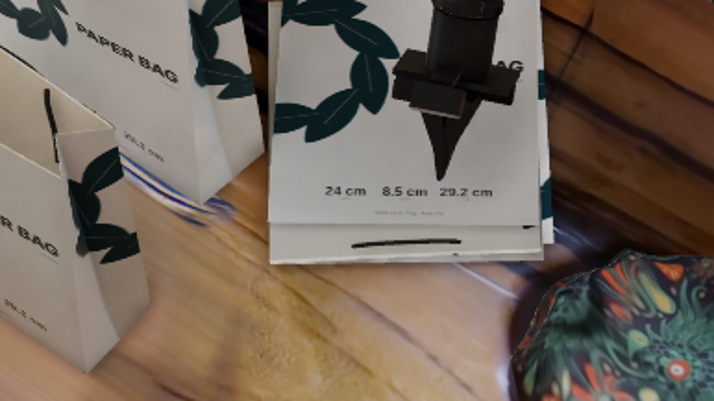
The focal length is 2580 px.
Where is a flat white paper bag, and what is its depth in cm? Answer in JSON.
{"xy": [289, 235], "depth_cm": 231.6}
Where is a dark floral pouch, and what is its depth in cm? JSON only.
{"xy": [664, 379], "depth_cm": 220.9}
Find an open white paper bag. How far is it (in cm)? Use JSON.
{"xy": [139, 63], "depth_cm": 222.2}
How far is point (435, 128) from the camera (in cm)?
222.0
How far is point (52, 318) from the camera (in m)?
2.20
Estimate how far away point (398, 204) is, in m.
2.33
